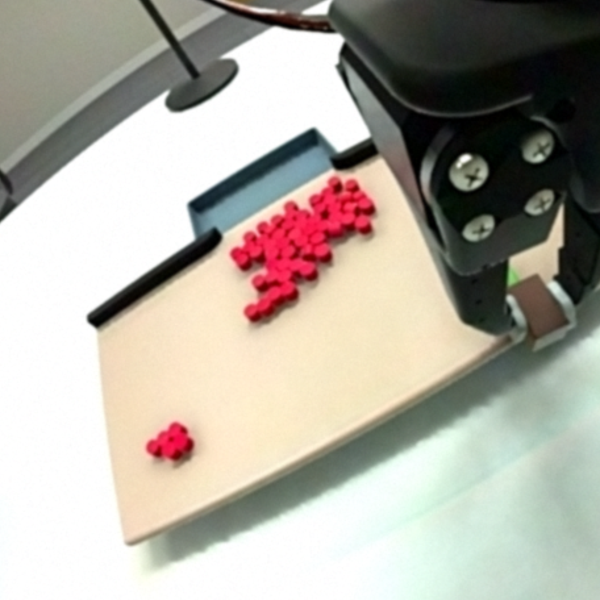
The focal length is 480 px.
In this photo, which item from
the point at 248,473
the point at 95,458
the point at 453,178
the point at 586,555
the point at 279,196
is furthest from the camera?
the point at 279,196

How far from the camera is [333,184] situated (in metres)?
0.195

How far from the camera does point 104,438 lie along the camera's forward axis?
0.200 m

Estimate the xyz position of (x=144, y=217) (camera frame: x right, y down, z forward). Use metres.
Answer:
(-0.099, -0.053, 0.288)

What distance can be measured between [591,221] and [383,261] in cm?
8.3

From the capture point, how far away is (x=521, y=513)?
4.67 inches

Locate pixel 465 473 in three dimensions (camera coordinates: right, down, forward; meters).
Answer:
(0.051, 0.053, 0.133)

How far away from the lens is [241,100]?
0.326m

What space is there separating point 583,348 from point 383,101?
0.121 meters

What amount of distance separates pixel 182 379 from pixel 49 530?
4.18 inches

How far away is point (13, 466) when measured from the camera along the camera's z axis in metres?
0.216

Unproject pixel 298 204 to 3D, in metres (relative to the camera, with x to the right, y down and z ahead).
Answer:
(-0.001, -0.042, 0.205)

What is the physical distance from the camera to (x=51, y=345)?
10.14 inches

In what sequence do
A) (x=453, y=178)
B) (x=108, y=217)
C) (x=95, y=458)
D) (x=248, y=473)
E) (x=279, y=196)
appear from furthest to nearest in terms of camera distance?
(x=108, y=217), (x=279, y=196), (x=95, y=458), (x=248, y=473), (x=453, y=178)

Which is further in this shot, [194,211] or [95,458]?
[194,211]

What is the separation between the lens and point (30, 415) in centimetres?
23.2

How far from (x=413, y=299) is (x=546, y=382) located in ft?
0.172

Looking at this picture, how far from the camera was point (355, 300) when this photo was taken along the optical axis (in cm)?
16.4

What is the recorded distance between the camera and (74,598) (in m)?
0.158

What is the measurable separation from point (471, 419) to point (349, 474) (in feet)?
0.144

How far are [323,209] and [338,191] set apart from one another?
16 mm

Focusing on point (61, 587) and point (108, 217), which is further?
point (108, 217)
